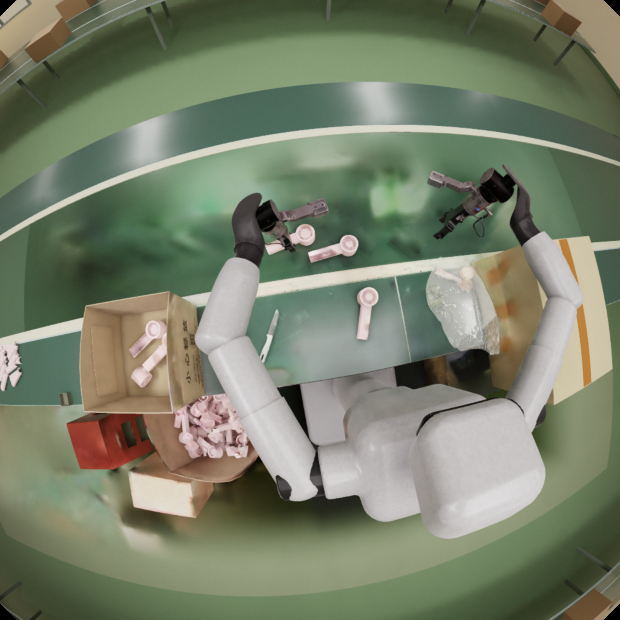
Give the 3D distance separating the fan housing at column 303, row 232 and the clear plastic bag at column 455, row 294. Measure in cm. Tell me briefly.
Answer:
Looks like 55.4 cm.
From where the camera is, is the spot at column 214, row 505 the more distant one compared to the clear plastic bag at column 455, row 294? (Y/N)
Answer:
Y
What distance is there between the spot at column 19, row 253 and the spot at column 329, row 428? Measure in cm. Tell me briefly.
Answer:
Estimated: 185.9 cm.
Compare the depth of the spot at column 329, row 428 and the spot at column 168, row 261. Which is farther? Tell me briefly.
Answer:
The more distant is the spot at column 329, row 428.
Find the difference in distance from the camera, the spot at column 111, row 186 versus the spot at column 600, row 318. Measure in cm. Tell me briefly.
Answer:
My estimate is 37.2 cm.
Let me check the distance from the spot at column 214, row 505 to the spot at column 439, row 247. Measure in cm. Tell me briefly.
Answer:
It comes to 194.2 cm.
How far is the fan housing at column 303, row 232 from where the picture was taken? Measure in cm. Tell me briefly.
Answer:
It's about 93.3 cm away.
